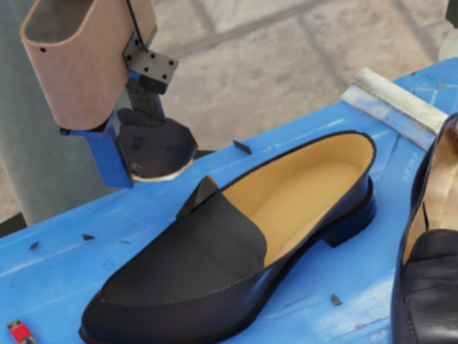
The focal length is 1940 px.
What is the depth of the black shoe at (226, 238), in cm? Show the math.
True size ≈ 10.6 cm
Edge pixels: (190, 196), (273, 294)
Apparent size = √((273 − 190)² + (294 − 196)²) = 128 px
Depth = focal length × true size ÷ apparent size = 1940 × 10.6 ÷ 128 = 160.7 cm
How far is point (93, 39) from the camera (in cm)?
150.5
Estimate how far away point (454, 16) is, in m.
1.547
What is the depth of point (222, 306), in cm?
157.3
